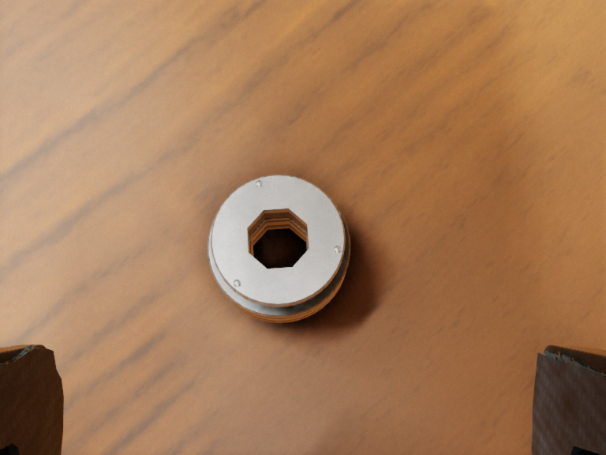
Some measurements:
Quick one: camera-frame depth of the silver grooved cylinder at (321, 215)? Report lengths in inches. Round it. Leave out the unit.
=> 5
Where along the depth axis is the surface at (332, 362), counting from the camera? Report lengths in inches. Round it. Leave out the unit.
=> 6
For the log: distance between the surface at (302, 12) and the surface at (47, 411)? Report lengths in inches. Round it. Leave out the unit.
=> 4
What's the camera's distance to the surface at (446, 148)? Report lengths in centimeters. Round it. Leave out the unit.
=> 15
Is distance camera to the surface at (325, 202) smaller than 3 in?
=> No
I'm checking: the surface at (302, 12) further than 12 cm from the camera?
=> Yes
